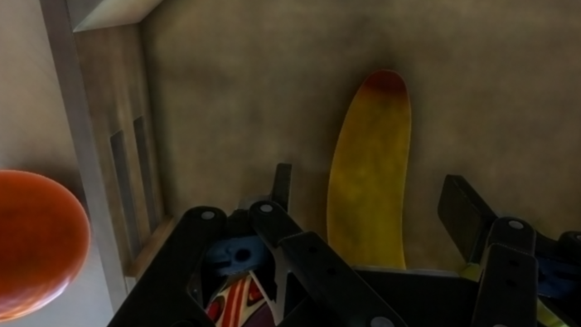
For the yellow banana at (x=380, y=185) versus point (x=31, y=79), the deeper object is point (x=31, y=79).
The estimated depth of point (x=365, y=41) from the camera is 16 centimeters.
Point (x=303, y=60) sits 16 centimeters from the camera.
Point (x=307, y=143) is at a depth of 18 centimeters.
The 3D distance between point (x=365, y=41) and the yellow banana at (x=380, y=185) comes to 6 centimeters.
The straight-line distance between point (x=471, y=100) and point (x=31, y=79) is 21 centimeters.
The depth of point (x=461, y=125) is 17 centimeters.
